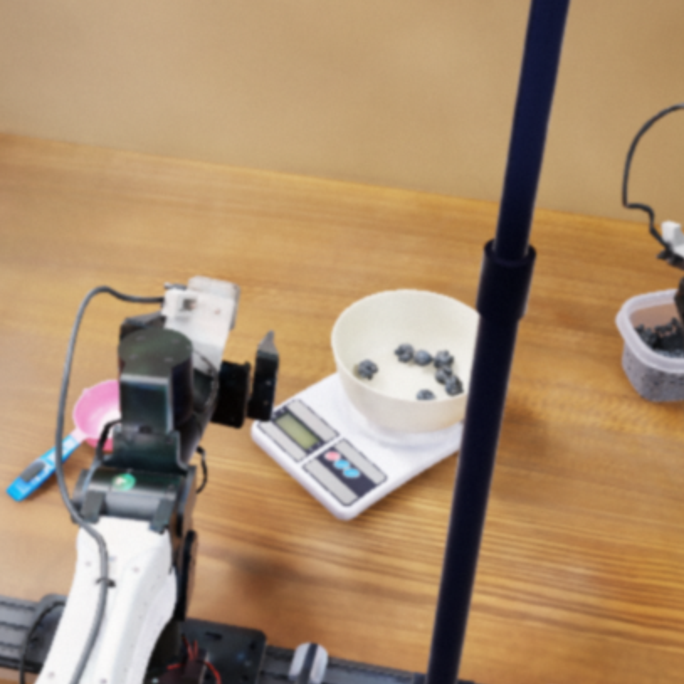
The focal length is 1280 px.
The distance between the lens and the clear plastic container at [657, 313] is 4.6 ft.
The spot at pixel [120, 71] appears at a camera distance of 5.3 ft.
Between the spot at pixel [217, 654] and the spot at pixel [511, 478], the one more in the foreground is the spot at pixel [217, 654].
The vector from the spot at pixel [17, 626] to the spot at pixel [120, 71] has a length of 2.6 ft.
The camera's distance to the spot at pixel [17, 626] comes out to 3.6 ft.
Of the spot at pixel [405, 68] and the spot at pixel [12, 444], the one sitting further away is the spot at pixel [405, 68].
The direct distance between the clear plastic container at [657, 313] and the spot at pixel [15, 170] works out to 2.7 ft.
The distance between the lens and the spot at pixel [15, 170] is 5.4 ft.
